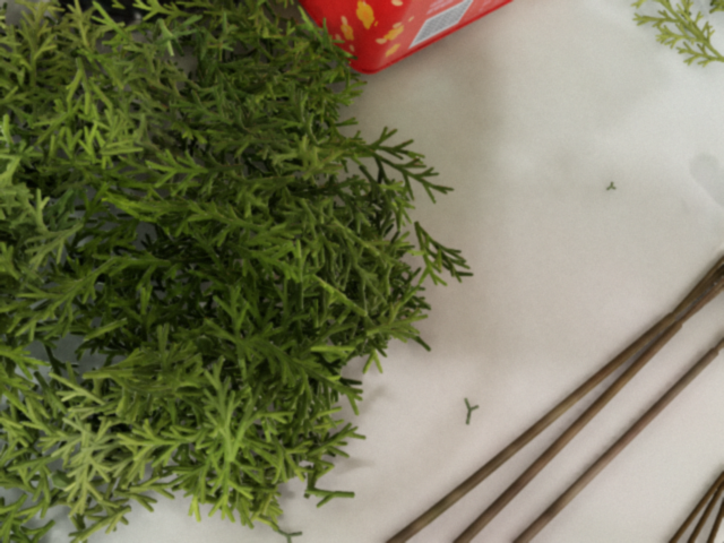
1. How far does the bushy green sprig at (42, 51) lie from the point of view of this shot (inches)?
14 inches.
2. Please estimate how far the point at (252, 304) lies from the bushy green sprig at (42, 51). Report lengths in inches.
6 inches.
3. Give me the depth of the point at (7, 126). Report lengths in inches.
13 inches.
4. depth of the point at (312, 240)
Report lengths in inches.
13 inches.
5. How far from the camera would you say the point at (51, 129) is (inches)?
14 inches.
